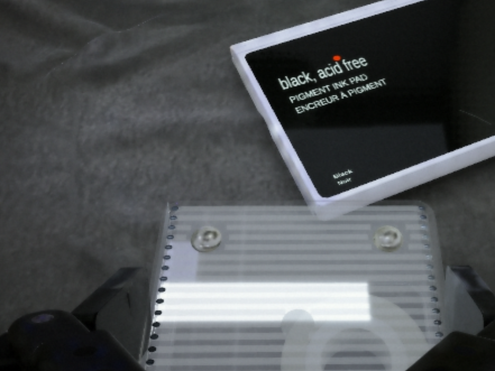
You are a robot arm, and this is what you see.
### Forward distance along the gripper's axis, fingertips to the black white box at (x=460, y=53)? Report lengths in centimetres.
approx. 15.3 cm

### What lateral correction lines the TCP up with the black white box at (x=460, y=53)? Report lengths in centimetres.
7.8 cm to the right

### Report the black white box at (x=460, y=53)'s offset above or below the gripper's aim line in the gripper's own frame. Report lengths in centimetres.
7.5 cm up

